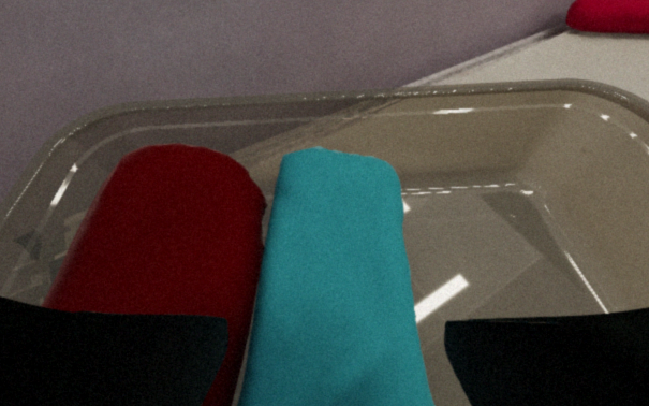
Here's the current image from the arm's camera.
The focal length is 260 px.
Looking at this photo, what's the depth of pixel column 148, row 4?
8.0 inches

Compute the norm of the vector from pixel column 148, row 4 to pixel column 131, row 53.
1.6 inches

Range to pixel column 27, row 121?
8.7 inches

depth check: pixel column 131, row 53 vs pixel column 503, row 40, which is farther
pixel column 503, row 40

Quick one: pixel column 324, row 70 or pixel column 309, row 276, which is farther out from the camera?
pixel column 324, row 70

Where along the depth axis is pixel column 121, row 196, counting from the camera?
6.5 inches

